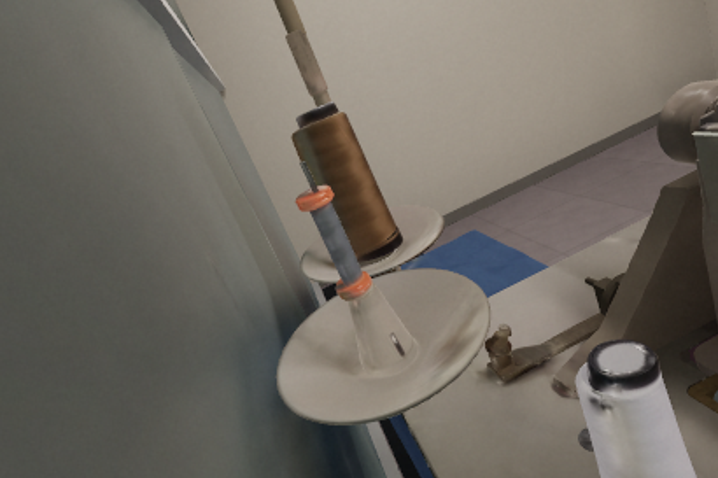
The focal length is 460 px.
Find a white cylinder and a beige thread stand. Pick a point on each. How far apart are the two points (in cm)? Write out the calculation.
White cylinder: at (629, 429), depth ≈ 25.6 cm
Beige thread stand: at (384, 337), depth ≈ 24.7 cm
Difference in the image plane ≈ 14.6 cm
Depth difference = 25.6 − 24.7 = 0.9 cm
Total distance = √(difference in the image plane² + depth difference²) = √(14.6² + 0.9²) = 14.6 cm
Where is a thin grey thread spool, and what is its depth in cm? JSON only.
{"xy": [331, 226], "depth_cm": 23.3}
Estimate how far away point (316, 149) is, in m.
0.345
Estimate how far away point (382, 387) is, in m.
0.245
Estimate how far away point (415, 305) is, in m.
0.290
